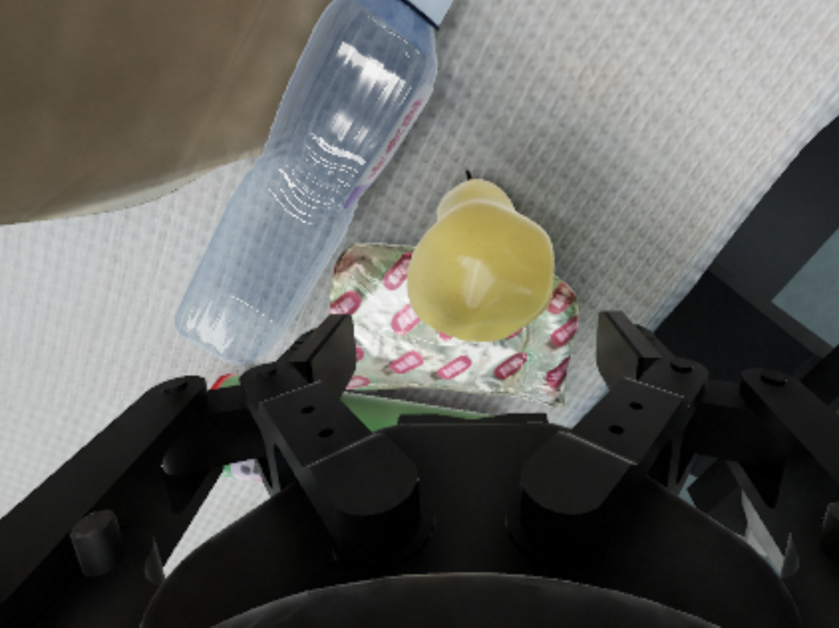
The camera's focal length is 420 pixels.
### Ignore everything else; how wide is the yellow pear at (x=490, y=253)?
6.7 centimeters

